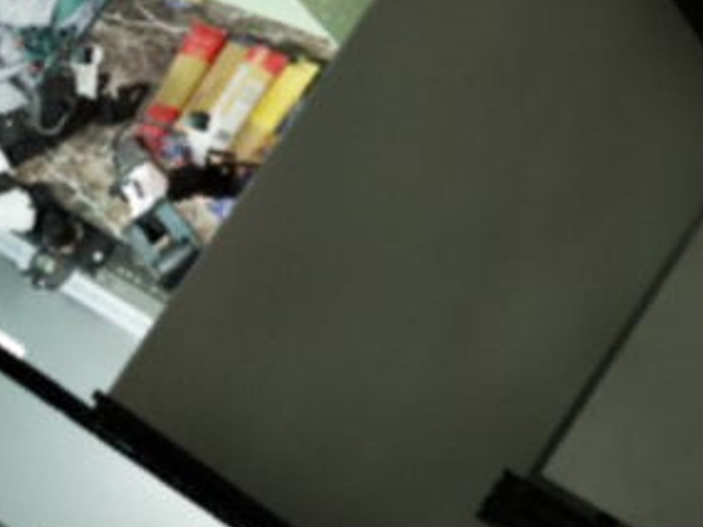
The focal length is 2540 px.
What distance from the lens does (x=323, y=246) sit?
134.95 inches

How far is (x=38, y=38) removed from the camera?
4774 millimetres

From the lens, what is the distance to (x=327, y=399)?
358.0 centimetres

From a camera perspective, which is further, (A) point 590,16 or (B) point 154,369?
(A) point 590,16

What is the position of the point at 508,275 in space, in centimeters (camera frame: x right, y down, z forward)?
(23.4, 1.8, 379.3)

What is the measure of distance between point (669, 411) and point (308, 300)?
2.431 feet

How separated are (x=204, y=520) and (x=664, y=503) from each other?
79.9 centimetres

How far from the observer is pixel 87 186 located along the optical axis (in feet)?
15.165

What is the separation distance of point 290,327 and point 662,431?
745 mm

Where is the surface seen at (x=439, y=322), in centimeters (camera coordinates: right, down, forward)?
(12.8, 8.7, 370.8)

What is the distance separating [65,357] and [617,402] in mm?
1053

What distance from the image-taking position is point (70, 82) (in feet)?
14.134

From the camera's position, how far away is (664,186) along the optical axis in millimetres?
4019

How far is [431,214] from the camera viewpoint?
358.4 cm

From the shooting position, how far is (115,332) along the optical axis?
14.604 ft

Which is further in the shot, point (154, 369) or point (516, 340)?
point (516, 340)

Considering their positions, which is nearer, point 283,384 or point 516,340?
point 283,384
